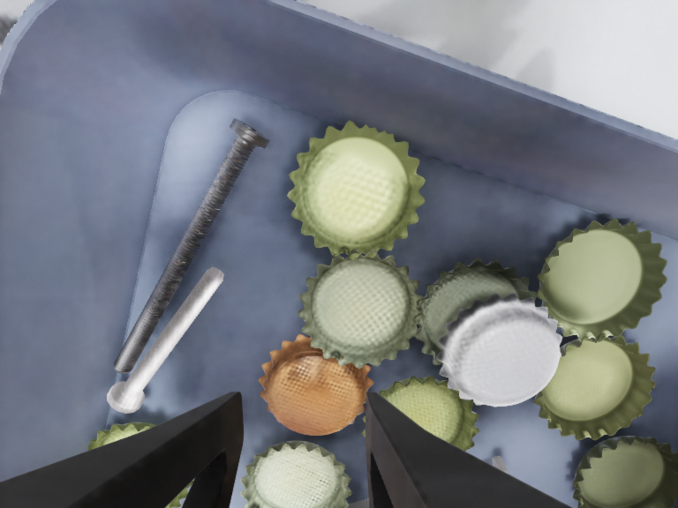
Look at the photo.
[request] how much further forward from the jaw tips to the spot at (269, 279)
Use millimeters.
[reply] 10 millimeters
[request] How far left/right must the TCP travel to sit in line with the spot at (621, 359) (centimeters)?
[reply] 8.7 centimeters right
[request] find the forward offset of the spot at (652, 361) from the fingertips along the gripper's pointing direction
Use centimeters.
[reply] 1.1 centimeters
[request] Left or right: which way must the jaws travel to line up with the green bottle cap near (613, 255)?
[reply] Right
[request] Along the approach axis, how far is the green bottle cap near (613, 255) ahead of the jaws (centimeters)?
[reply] 0.9 centimeters
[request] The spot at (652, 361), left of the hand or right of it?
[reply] Right
